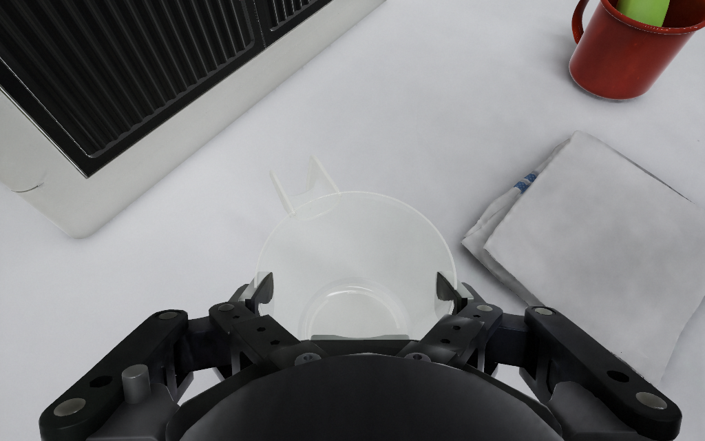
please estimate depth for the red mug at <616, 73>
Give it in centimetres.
36.6 cm
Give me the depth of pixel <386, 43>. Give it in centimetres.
45.2 cm
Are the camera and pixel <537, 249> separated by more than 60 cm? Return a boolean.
false
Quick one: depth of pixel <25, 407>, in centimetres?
25.5 cm
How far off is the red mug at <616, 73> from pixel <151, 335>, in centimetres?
43.2 cm
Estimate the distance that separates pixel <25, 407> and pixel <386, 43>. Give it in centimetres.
45.9 cm
